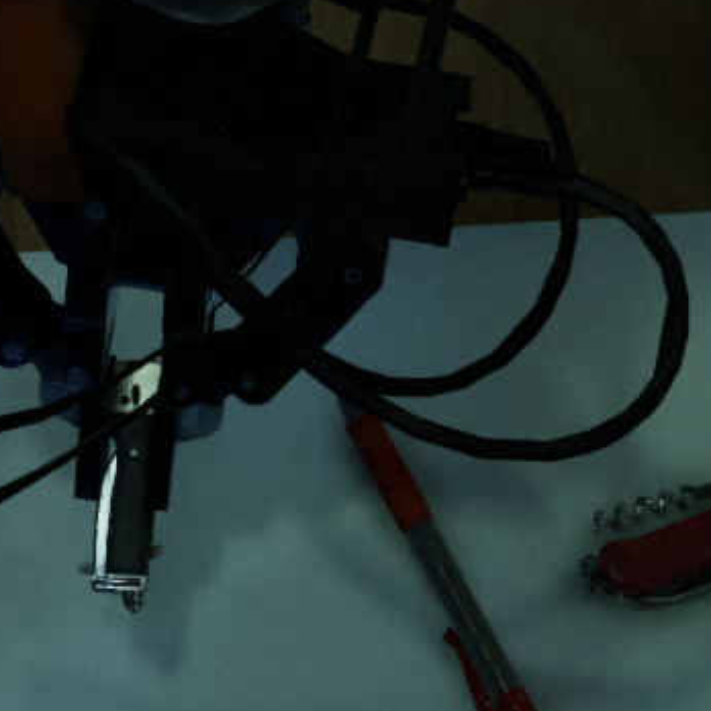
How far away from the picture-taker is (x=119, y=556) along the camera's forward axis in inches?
39.83

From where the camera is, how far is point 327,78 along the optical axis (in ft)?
2.792

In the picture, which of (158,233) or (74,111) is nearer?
(74,111)

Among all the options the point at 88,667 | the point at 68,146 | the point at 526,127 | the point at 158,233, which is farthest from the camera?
the point at 526,127

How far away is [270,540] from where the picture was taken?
1108 mm

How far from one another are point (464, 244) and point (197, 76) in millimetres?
304

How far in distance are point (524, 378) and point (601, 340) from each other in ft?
0.094

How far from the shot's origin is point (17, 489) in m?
0.710

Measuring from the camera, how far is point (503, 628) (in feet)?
3.622

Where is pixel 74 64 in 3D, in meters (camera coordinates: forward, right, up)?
(0.834, -0.066, 0.068)

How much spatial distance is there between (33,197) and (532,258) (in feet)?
1.046

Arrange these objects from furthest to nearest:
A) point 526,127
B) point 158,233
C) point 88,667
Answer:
point 526,127, point 88,667, point 158,233

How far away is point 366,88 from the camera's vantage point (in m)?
0.852

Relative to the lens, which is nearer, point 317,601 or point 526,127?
point 317,601

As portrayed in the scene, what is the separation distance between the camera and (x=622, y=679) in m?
1.101

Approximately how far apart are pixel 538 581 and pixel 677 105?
2.877 ft

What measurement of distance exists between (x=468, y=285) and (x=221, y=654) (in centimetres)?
14.5

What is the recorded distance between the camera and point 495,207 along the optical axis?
192.8cm

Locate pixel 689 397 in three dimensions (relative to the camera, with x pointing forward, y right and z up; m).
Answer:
(1.130, 0.106, -0.013)

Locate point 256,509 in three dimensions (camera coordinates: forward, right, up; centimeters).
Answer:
(111.0, -3.1, -4.8)

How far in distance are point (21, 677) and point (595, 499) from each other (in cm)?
18.8

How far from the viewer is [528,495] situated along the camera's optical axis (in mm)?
1117
